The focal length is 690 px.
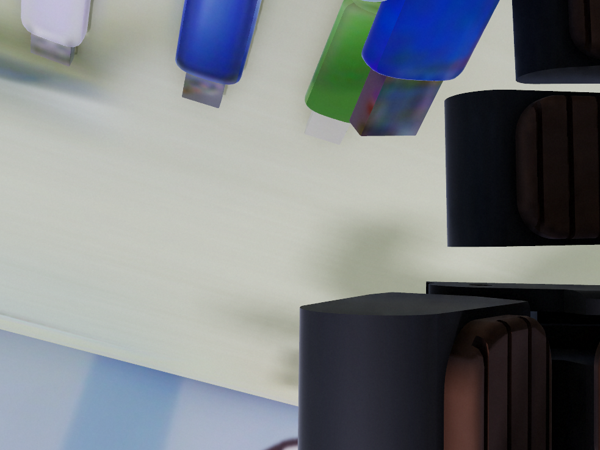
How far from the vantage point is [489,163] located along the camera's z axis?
8.5cm

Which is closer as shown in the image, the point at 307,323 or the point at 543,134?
the point at 307,323

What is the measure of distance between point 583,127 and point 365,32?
0.106 metres

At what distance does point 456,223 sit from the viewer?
0.289ft

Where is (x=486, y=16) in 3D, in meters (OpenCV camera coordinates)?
(0.028, -0.032, 0.106)

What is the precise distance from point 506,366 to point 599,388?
0.055 feet

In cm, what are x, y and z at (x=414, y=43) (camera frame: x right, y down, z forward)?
(1.7, -2.7, 10.3)

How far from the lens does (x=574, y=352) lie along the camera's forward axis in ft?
0.241

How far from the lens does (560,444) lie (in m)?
0.068

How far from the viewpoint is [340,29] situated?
183mm

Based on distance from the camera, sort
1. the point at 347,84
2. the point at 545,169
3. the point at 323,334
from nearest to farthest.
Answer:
1. the point at 323,334
2. the point at 545,169
3. the point at 347,84

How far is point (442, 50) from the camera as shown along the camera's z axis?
0.106 metres

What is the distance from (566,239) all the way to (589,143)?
0.012 metres

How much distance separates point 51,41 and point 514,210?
6.49 inches

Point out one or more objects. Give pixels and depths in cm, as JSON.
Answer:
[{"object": "blue usb flash drive", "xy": [451, 25], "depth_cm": 10.3}]

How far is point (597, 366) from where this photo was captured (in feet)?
0.209

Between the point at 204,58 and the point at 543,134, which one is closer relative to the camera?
the point at 543,134

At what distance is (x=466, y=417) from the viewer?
0.158 feet
